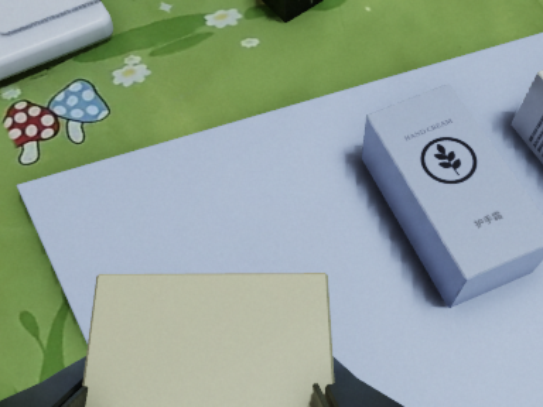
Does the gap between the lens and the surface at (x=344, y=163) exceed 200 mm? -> Yes.
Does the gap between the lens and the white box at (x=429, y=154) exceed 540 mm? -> No.
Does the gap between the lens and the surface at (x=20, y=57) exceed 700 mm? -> No.
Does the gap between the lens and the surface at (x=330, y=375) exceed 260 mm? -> No.
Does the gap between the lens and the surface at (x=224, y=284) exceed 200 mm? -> No.
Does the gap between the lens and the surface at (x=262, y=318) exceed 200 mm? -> No.
